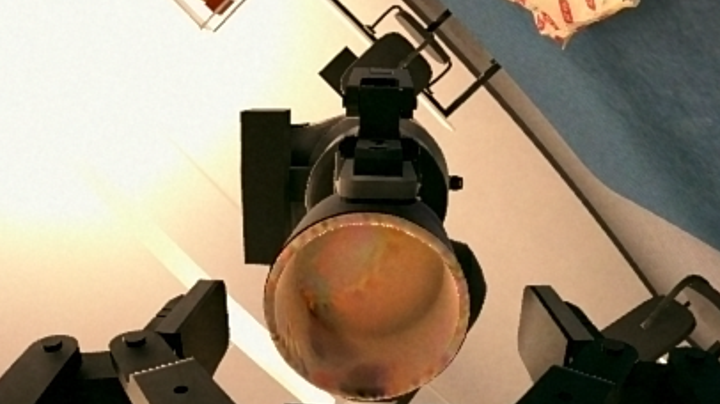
- Estimate the distance between the fingertips and the cup located at (328, 295). No need to be exact. Write numbers in words.
- three centimetres
- How far do I need to slide sideways to line up with pixel (717, 103)? No need to be exact. Write numbers in words.
- twenty-two centimetres right
- Pixel (717, 103): still ahead of the fingertips after they advance 30 centimetres in the direction they face? Write 1 for yes and 0 for no.
- 0
- To aim straight at pixel (717, 103), how far up or down in the gripper frame should the gripper travel? No need to be exact. Write numbers in words.
- six centimetres up
